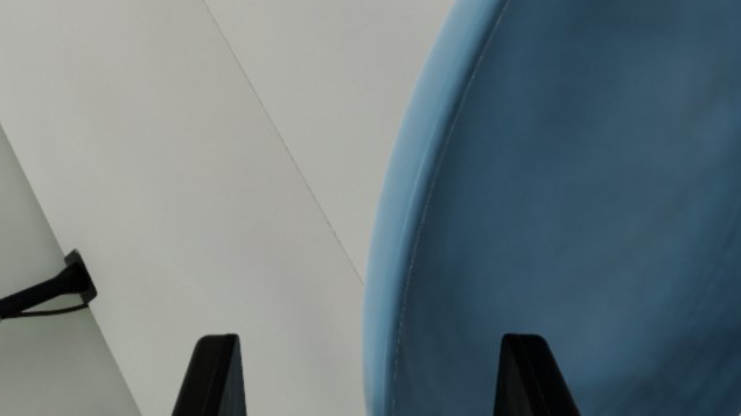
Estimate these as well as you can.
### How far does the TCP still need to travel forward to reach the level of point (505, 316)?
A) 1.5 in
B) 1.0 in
A) 1.5 in

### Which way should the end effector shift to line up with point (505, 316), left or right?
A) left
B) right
B) right

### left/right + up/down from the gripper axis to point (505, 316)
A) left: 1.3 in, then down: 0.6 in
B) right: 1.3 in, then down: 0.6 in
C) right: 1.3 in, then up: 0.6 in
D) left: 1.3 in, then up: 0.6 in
B) right: 1.3 in, then down: 0.6 in

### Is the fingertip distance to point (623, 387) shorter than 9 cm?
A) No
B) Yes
A) No

